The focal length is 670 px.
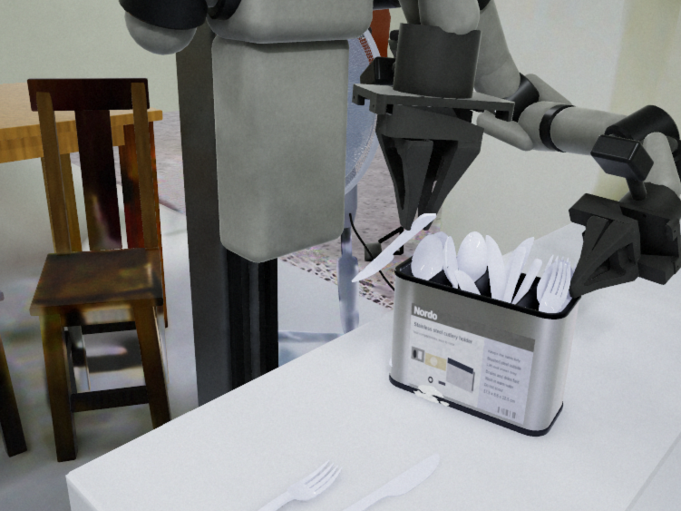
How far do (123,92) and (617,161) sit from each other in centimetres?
141.5

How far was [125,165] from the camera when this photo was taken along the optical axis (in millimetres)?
2085

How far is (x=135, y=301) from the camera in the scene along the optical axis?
1.557 m

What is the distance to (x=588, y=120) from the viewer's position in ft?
2.721

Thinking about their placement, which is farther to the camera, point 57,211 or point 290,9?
point 57,211

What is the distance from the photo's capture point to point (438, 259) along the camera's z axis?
2.330 feet

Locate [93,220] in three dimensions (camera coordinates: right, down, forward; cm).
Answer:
(-66.1, -9.5, 178.6)

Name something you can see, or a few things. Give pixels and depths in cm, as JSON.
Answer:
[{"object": "chair", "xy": [92, 305], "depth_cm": 153.4}, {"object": "white knife", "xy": [377, 263], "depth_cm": 57.9}, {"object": "white spoon", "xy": [448, 260], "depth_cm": 71.4}]

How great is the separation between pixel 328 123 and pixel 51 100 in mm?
1096

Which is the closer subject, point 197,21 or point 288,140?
point 197,21

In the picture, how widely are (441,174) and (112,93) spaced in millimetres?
1436

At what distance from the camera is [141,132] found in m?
1.748

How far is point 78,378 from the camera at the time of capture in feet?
6.330

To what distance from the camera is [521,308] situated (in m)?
0.614

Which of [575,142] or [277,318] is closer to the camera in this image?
[575,142]

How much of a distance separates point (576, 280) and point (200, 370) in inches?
27.28

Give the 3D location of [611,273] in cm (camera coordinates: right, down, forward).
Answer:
(26.7, 1.8, 65.7)

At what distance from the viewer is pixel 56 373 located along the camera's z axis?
1.582m
